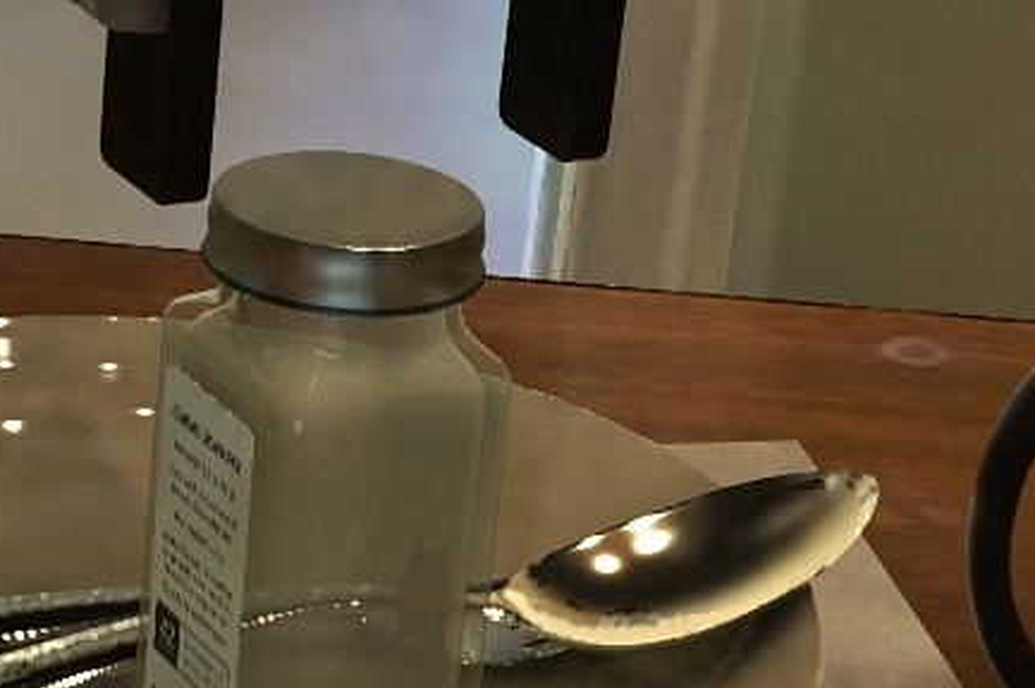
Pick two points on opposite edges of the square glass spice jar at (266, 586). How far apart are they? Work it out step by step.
Real size: about 5.6 cm
Edges: (143, 575), (489, 606)
Size in the image = sqrt((489 - 143)^2 + (606 - 575)^2) = 347 px
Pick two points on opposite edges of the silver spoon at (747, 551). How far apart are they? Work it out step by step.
Real size: about 6.5 cm
Edges: (526, 630), (874, 506)
Size in the image = sqrt((874 - 526)^2 + (630 - 506)^2) = 369 px
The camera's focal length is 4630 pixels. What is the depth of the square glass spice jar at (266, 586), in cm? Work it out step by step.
Distance = focal length * real size / size in the image = 4630 * 5.6 / 347 = 74.7 cm
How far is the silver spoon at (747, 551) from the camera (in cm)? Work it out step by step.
Distance = focal length * real size / size in the image = 4630 * 6.5 / 369 = 81.6 cm
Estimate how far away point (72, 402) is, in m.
0.860
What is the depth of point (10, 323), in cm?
86.1
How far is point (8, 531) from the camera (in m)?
0.831
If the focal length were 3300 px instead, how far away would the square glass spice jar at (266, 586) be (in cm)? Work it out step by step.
Distance = focal length * real size / size in the image = 3300 * 5.6 / 347 = 53.3 cm
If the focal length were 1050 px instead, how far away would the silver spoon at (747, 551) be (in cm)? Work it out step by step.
Distance = focal length * real size / size in the image = 1050 * 6.5 / 369 = 18.5 cm
